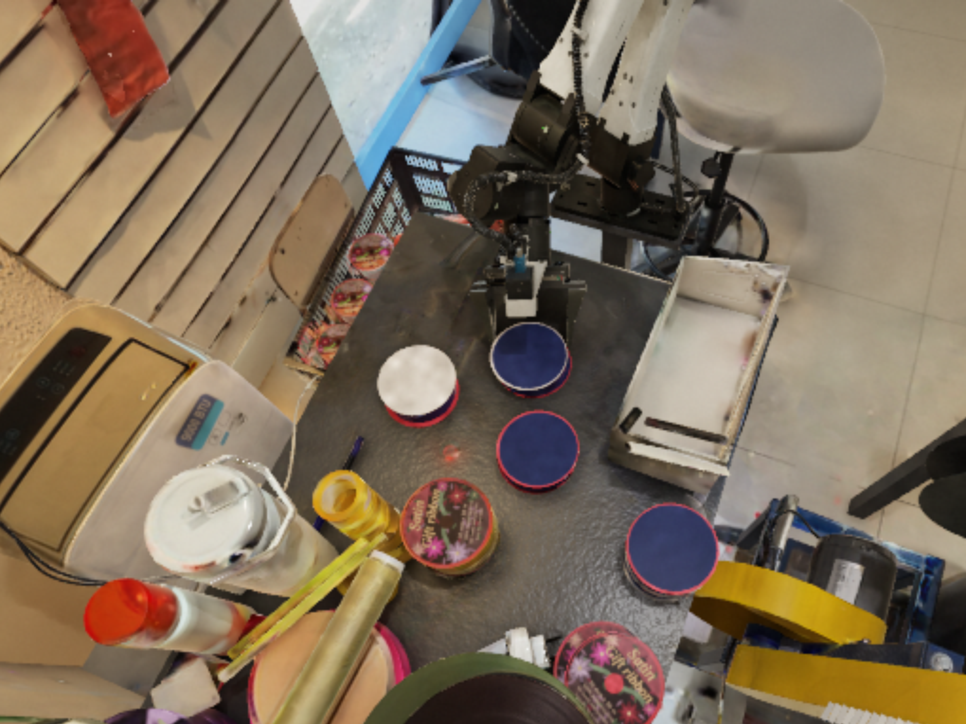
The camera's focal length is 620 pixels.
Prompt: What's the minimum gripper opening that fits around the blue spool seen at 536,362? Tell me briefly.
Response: Probably around 4.0in.

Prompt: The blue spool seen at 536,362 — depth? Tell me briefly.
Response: That's 30.6in.

